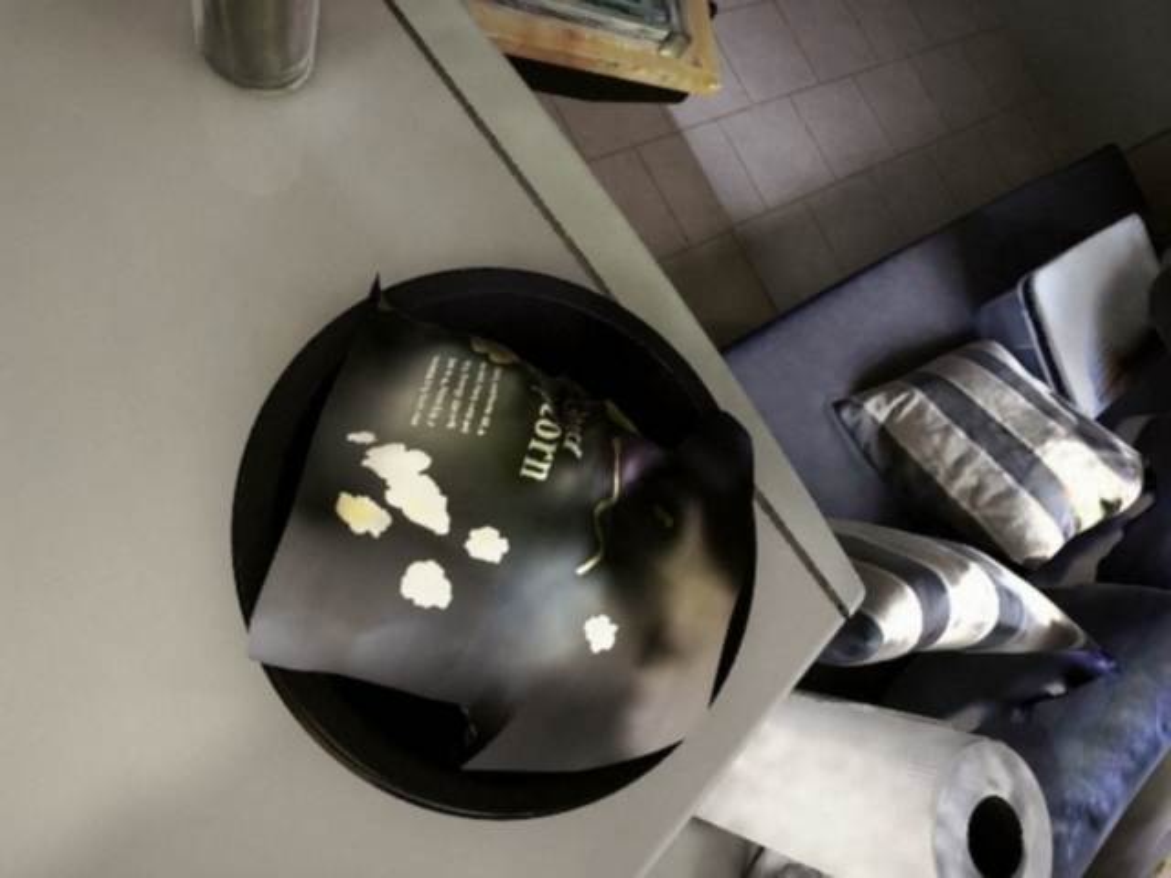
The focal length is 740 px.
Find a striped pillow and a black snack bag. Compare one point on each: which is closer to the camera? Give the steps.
Striped pillow: pixel (1052, 489), depth ≈ 128.5 cm
Black snack bag: pixel (560, 642), depth ≈ 21.5 cm
Comparison: 21.5 < 128.5
Closer: black snack bag
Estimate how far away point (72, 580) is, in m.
0.232
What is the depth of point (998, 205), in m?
1.777
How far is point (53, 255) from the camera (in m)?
0.250
